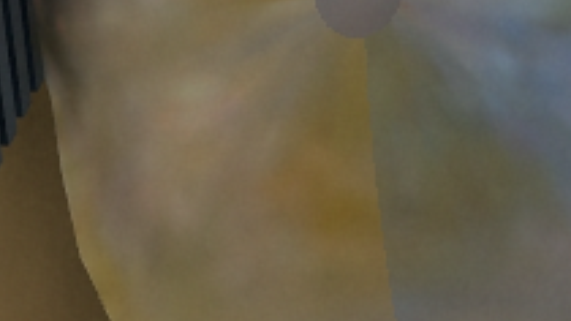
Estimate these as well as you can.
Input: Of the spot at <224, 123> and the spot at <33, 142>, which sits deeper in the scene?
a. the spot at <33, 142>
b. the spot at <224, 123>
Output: a
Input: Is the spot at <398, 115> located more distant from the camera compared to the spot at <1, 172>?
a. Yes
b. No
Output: b
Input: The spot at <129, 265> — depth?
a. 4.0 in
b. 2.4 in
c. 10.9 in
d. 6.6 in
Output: a
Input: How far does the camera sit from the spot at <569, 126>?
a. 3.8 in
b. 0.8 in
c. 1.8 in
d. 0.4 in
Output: a
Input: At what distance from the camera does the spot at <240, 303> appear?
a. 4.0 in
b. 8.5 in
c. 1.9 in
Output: a
